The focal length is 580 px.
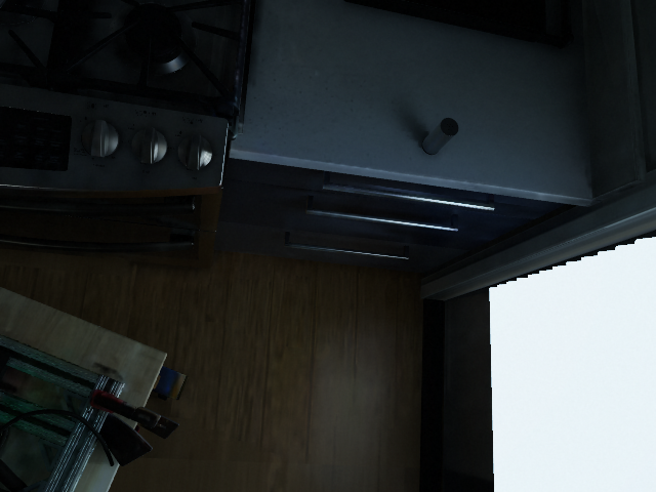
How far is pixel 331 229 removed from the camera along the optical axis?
1.431 metres

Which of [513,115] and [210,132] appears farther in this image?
[513,115]

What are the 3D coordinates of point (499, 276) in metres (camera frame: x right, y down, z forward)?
(0.445, 0.078, 1.505)

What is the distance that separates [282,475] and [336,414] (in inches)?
9.21

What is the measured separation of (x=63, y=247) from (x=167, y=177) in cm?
50.9

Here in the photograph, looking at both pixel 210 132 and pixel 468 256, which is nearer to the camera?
pixel 210 132

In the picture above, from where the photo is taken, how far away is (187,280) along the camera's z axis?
175.6 centimetres

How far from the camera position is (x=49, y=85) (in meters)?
0.861

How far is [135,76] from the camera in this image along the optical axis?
0.956 metres

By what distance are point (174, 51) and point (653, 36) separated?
818 millimetres

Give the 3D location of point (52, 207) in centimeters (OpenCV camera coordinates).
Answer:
(-46.7, -6.5, 98.6)

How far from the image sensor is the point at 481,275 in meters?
1.507

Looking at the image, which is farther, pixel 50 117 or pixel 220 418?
pixel 220 418

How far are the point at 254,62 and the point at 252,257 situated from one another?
3.003ft

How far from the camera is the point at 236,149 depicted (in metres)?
0.935

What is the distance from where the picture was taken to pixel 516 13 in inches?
43.00

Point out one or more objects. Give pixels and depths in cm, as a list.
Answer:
- canister (450, 129): 93.8 cm
- drawer (469, 228): 135.3 cm
- range knob (193, 151): 87.0 cm

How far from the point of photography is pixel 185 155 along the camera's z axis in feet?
2.906
